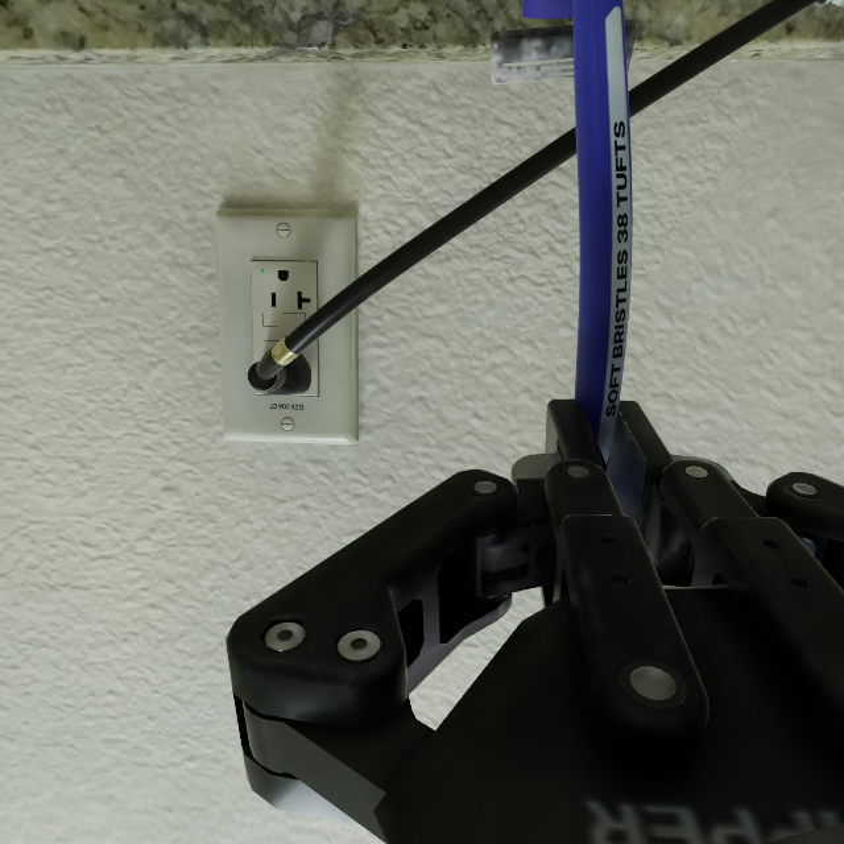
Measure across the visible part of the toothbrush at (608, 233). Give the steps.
True size ≈ 1.2 cm
Endpoints: (579, 233), (632, 233)
Size in the image = 632 − 579 = 53 px
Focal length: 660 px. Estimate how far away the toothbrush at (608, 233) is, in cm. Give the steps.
Distance = focal length × true size / size in the image = 660 × 1.2 / 53 = 14.9 cm
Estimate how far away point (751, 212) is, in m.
0.32
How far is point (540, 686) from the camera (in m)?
0.08
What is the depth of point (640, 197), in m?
0.32
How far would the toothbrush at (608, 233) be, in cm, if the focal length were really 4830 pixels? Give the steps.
Distance = focal length × true size / size in the image = 4830 × 1.2 / 53 = 109.4 cm
